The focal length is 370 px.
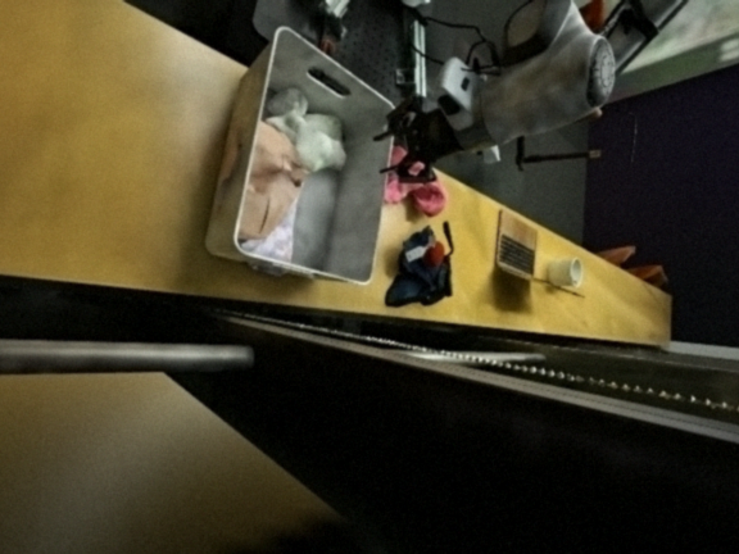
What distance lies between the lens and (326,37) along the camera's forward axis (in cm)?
81.7

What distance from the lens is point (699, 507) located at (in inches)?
7.19

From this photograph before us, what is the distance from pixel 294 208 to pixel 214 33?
3.701 feet

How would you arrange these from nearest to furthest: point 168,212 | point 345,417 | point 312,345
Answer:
point 345,417 → point 312,345 → point 168,212

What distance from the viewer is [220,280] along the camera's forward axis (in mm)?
680

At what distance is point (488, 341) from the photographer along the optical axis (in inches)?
53.80

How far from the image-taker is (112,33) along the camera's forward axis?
0.563 metres

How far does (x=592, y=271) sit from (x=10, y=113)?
91.79 inches

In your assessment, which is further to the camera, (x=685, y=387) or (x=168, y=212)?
(x=685, y=387)

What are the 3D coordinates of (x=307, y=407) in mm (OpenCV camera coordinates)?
(-73, 151, 421)

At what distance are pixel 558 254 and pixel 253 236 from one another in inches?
60.68

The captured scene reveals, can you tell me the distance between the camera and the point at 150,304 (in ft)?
3.481

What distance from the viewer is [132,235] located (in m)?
0.582

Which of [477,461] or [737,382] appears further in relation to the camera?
[737,382]

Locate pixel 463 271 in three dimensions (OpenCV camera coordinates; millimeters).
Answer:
(307, -18, 1230)

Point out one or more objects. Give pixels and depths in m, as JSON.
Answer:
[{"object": "storage basket", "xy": [340, 240], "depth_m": 0.814}, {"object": "laptop", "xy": [517, 241], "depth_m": 1.461}, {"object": "red ball", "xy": [431, 253], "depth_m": 0.987}]

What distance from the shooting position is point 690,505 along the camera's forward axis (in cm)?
18.5

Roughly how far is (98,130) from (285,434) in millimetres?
540
